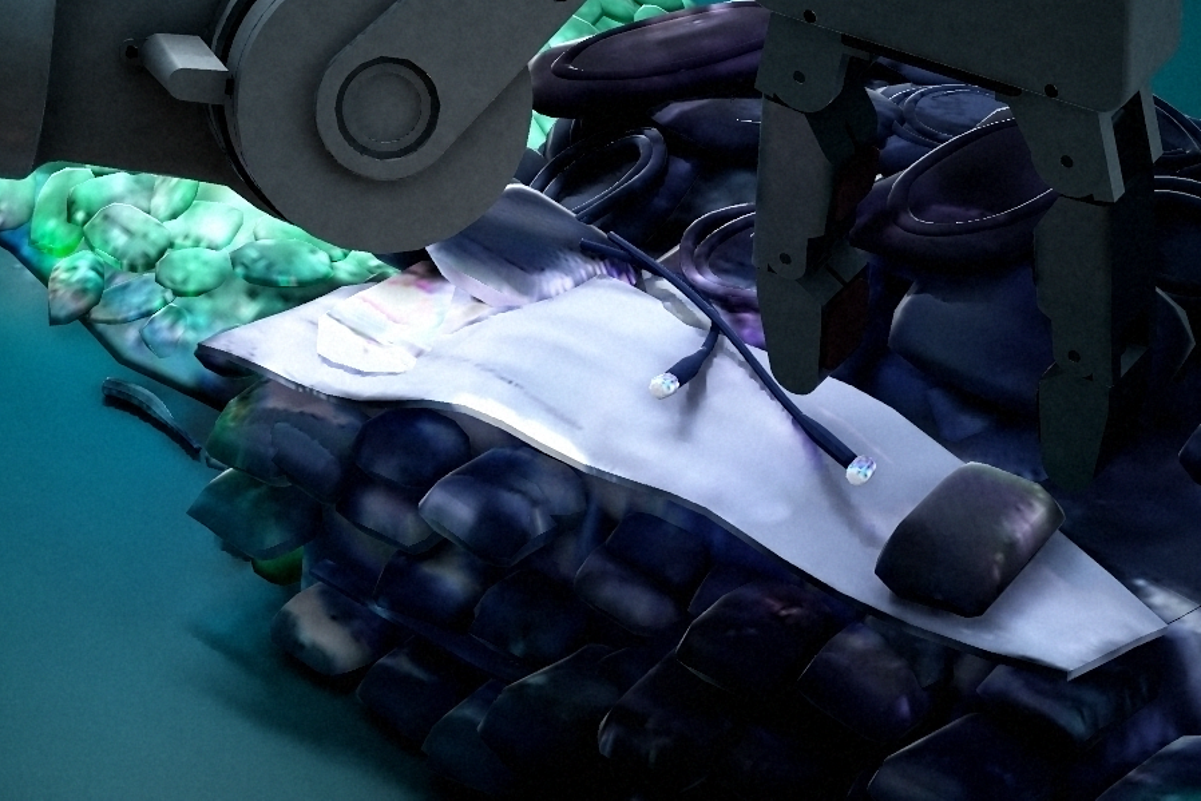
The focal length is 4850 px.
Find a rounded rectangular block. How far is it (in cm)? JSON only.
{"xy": [950, 534], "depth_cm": 179.8}
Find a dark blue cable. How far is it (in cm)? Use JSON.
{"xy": [833, 448], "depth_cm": 184.2}
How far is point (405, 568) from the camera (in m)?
1.953
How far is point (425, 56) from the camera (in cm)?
135.1
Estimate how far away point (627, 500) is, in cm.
189.6
